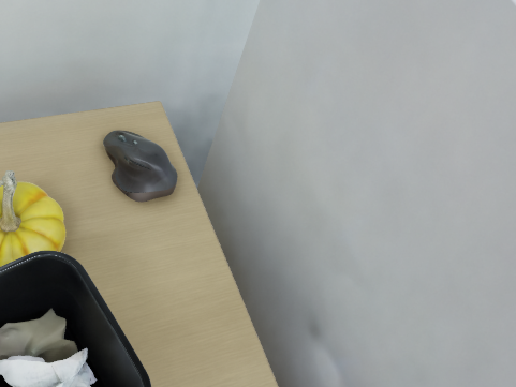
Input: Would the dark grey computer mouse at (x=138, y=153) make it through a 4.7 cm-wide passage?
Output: no
